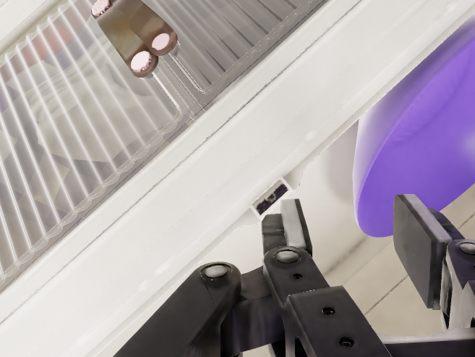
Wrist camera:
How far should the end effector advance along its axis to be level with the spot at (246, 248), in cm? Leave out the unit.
17.5
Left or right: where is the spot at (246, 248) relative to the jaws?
left
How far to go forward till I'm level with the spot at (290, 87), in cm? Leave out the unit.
10.1
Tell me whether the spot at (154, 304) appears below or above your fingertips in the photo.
Below.
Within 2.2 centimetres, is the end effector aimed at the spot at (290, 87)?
No.
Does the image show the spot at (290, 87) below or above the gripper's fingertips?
Above.
